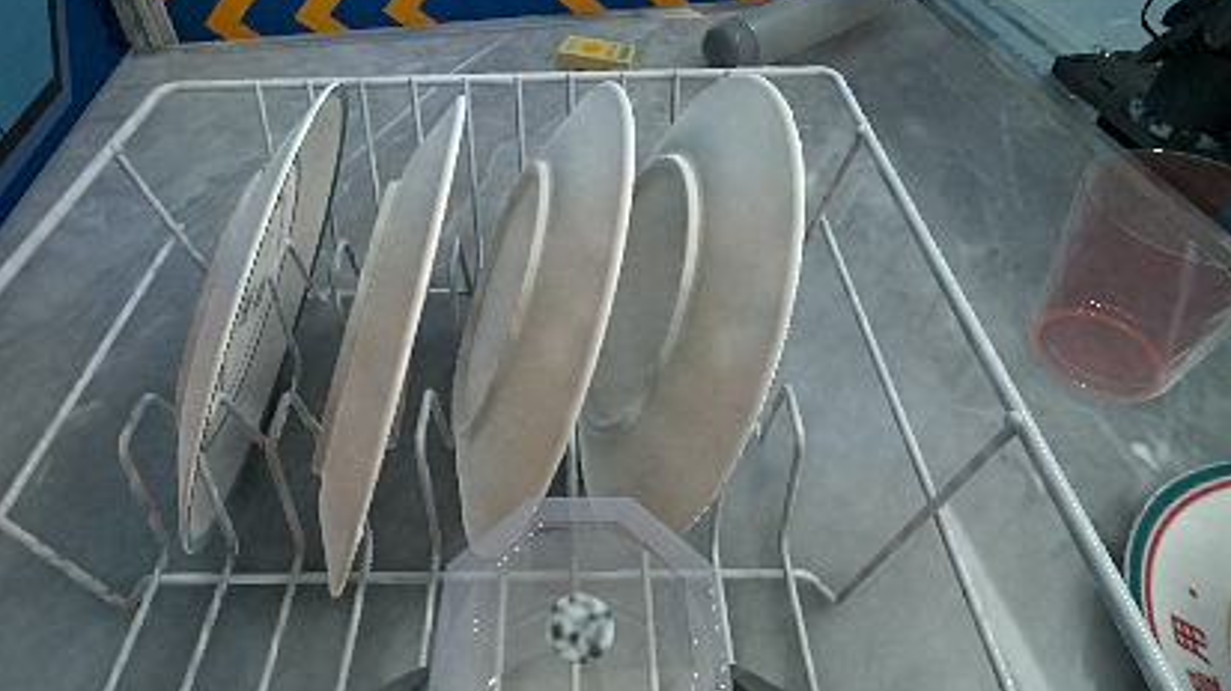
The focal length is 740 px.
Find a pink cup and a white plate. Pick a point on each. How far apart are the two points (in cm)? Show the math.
Pink cup: pixel (1214, 227), depth ≈ 33.2 cm
White plate: pixel (374, 361), depth ≈ 20.2 cm
Gap in the image plane ≈ 34.4 cm
Depth gap = 33.2 - 20.2 = 13.0 cm
Total distance = √(gap in the image plane² + depth gap²) = √(34.4² + 13.0²) = 36.8 cm
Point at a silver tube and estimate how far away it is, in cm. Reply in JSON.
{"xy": [830, 13], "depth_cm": 59.3}
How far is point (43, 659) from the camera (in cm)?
27.4
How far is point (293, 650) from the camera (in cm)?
27.3
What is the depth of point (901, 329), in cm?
38.2
